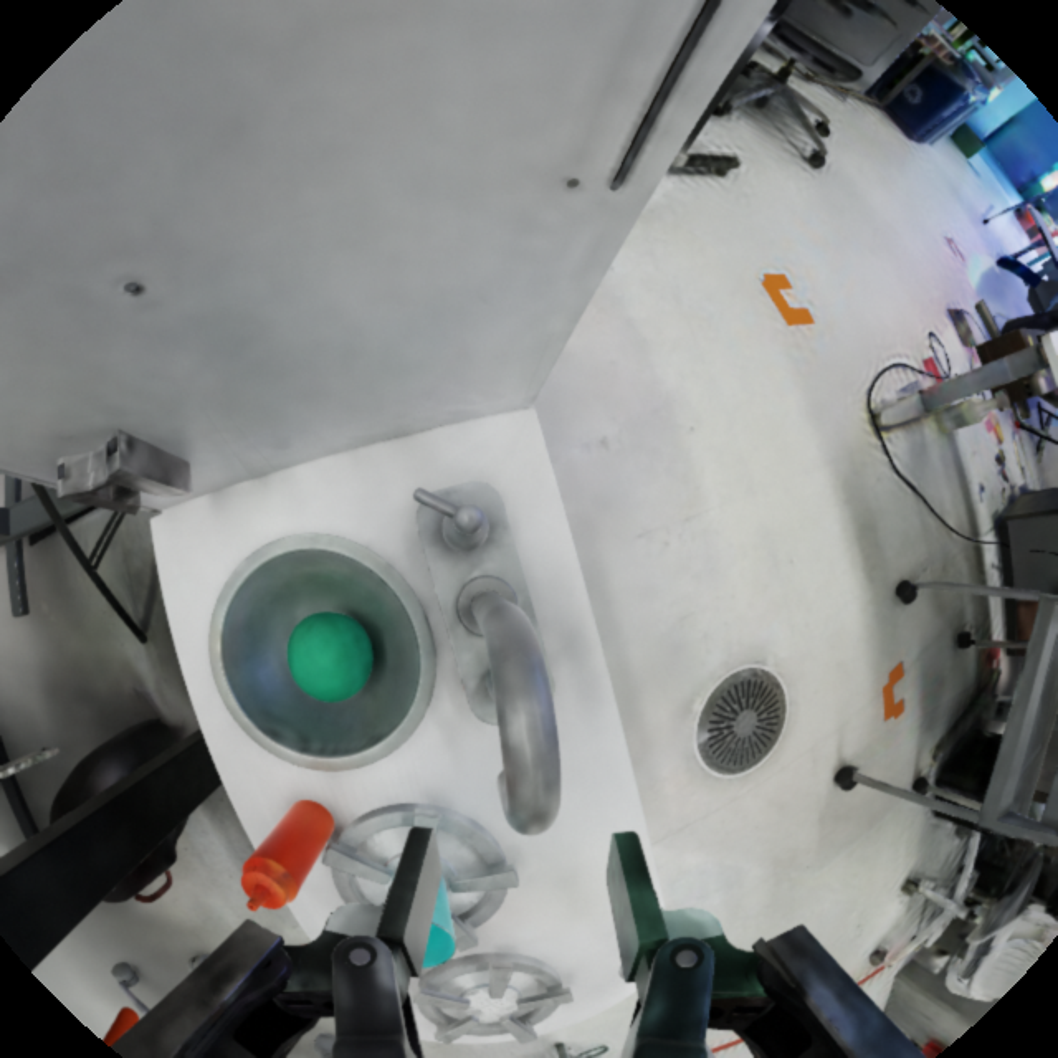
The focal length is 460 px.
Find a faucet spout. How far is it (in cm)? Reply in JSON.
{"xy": [516, 724], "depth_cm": 13.6}
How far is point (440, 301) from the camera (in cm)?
15.4
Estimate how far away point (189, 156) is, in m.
0.054
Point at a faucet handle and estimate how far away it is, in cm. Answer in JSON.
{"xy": [457, 533], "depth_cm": 25.2}
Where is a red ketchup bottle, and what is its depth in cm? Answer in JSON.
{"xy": [286, 842], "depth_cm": 20.3}
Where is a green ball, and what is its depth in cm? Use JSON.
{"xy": [341, 673], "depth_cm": 28.1}
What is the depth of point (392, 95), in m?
0.062
